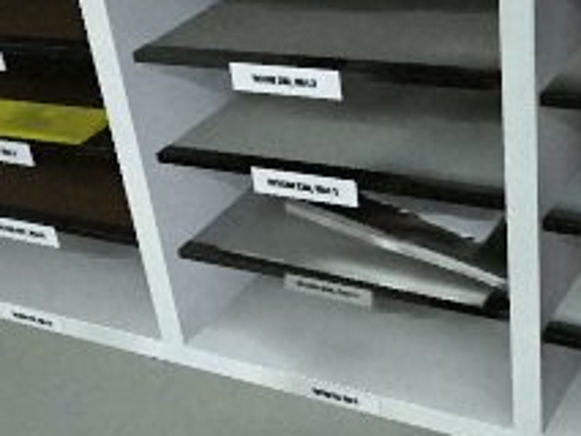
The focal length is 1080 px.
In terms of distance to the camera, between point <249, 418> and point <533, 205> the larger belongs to point <249, 418>.
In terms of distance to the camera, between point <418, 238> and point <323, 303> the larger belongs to point <323, 303>.
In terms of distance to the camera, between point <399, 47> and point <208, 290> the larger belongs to point <208, 290>.
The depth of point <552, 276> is 55 cm.
